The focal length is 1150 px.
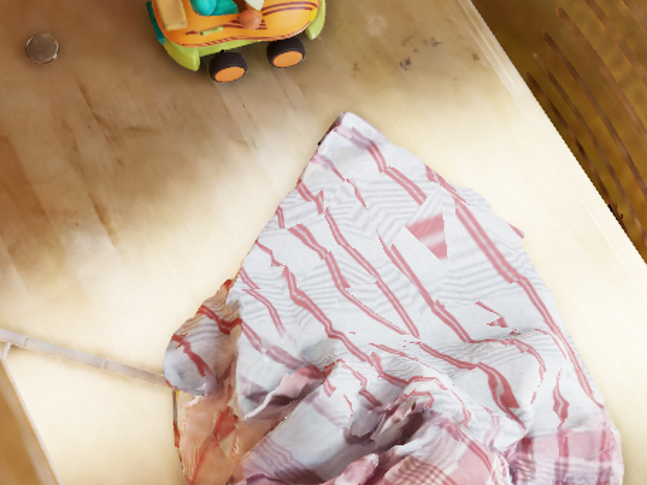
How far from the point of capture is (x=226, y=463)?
72.8 centimetres

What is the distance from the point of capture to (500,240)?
76.8cm

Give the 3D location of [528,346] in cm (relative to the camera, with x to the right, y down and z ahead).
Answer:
(12.7, 6.4, 71.0)

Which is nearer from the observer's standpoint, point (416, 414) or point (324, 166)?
point (416, 414)

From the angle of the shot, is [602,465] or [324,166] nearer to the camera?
[602,465]

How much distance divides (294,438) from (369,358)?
7.9 cm

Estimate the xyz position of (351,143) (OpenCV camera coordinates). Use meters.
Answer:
(0.019, -0.068, 0.789)

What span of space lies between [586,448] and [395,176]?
21.8 centimetres

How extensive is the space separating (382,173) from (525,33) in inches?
10.98

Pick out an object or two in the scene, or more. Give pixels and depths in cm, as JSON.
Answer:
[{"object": "red white cloth", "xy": [407, 457], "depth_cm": 62.2}]

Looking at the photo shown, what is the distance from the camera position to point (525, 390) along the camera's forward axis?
69.8 cm

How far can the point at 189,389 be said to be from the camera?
74.0 cm

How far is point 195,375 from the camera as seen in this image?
29.45 inches

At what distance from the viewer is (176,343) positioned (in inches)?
29.73

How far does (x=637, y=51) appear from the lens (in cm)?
85.9

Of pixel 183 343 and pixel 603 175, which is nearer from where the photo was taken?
pixel 183 343

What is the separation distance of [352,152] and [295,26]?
94 millimetres

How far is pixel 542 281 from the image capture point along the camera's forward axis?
760 mm
